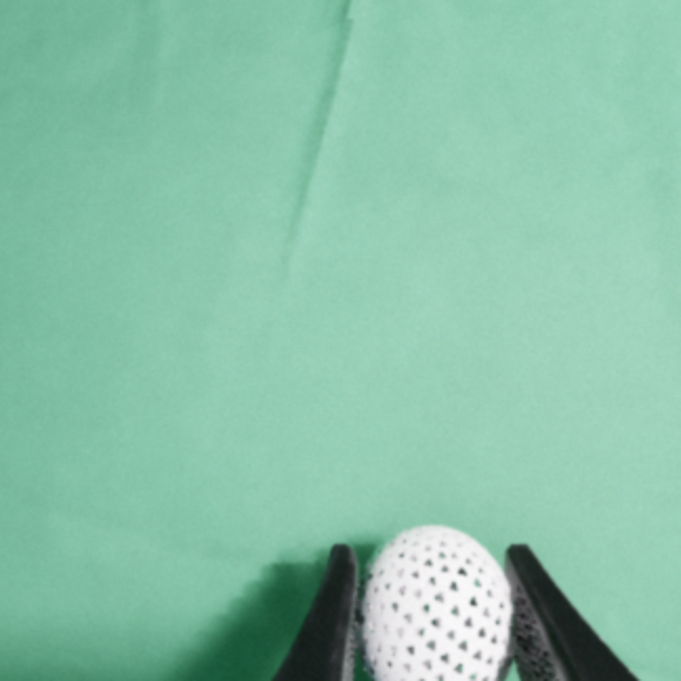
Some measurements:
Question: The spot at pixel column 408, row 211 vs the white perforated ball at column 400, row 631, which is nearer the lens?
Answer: white perforated ball at column 400, row 631

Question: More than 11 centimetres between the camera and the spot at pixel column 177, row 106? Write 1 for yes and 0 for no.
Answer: 1

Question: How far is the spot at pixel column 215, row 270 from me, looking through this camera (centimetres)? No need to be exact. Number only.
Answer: 18

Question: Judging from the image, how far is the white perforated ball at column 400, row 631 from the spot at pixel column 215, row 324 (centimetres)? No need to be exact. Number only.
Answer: 12

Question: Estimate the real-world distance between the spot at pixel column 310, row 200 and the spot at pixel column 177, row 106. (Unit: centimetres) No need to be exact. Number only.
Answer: 8

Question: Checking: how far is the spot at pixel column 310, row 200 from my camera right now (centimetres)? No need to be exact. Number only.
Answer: 18

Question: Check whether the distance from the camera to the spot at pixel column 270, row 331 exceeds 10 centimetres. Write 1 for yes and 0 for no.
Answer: 1

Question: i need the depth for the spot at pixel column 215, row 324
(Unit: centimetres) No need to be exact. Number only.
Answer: 18

